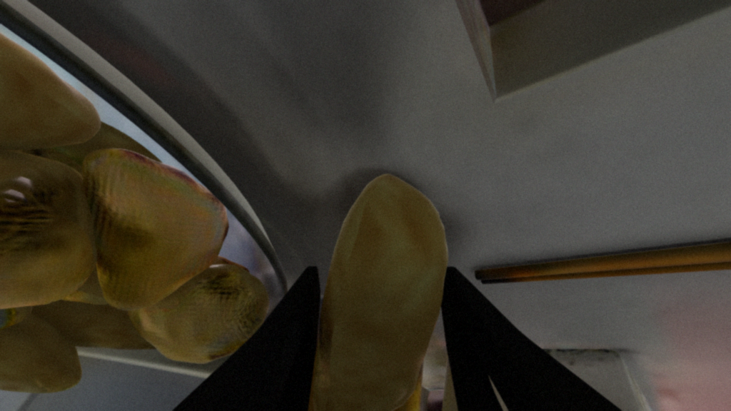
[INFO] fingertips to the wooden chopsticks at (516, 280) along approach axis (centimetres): 1.1
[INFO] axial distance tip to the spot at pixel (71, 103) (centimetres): 0.6
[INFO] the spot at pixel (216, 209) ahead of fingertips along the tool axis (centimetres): 1.2
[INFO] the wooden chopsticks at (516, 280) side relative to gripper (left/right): right
